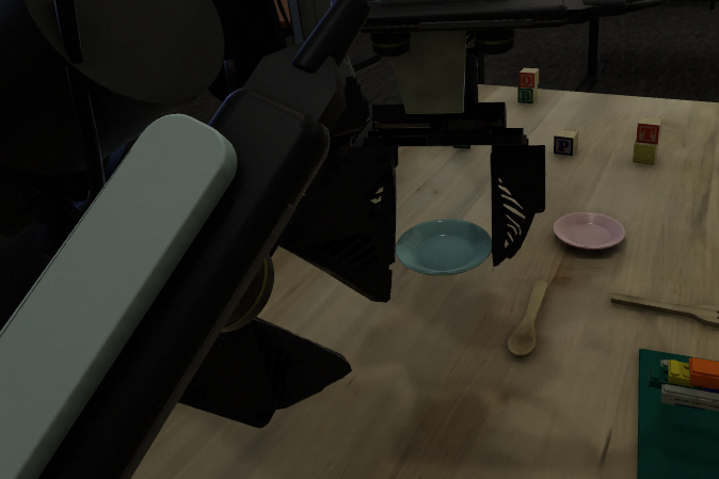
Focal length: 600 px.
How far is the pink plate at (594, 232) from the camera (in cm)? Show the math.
True size ≈ 7.9 cm
Edge pixels: (553, 230), (624, 230)
Size in the image = 624 - 553 = 71 px
Depth = focal length * true size / size in the image = 600 * 7.9 / 71 = 66.8 cm
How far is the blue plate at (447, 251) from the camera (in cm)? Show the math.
True size ≈ 7.8 cm
Edge pixels: (396, 247), (491, 247)
Size in the image = 491 - 396 = 95 px
Depth = focal length * true size / size in the image = 600 * 7.8 / 95 = 49.3 cm
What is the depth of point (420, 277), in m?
0.639
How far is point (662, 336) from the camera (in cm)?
53.3
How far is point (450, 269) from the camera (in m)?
0.472
